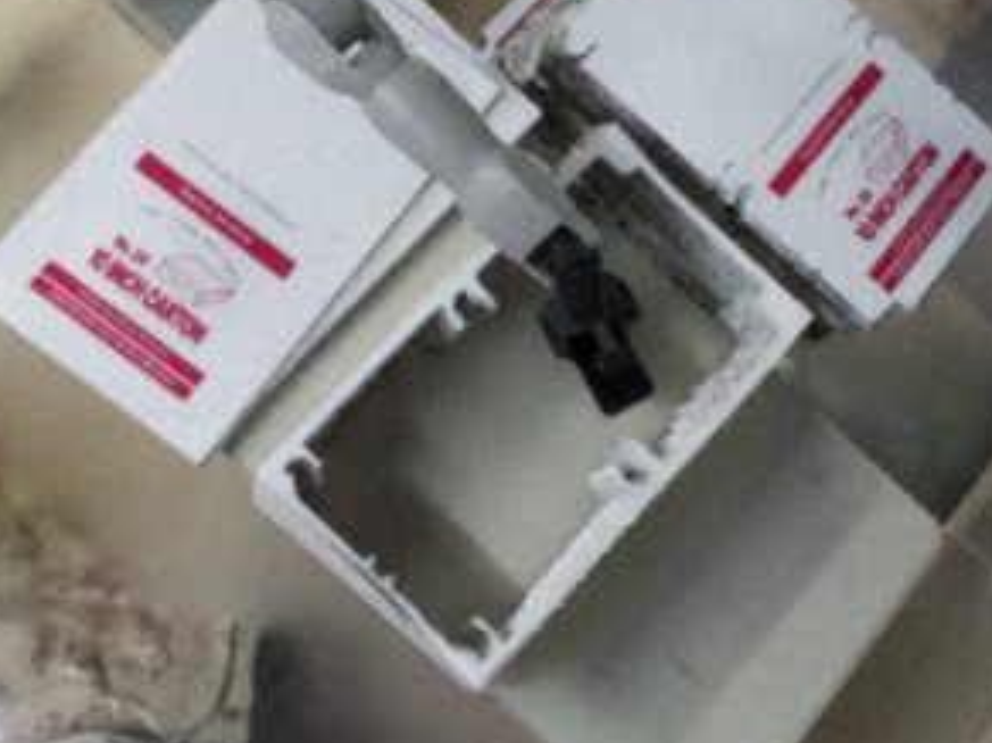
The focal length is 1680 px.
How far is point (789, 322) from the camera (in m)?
2.255
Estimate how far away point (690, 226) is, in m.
2.287
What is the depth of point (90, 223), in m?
2.195
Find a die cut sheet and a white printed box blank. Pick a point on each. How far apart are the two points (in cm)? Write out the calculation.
Die cut sheet: at (506, 110), depth ≈ 238.7 cm
White printed box blank: at (213, 226), depth ≈ 223.2 cm
Offset across the image ≈ 40.4 cm
Depth offset = 238.7 - 223.2 = 15.5 cm
Distance = sqrt(offset across the image^2 + depth offset^2) = sqrt(40.4^2 + 15.5^2) = 43.3 cm
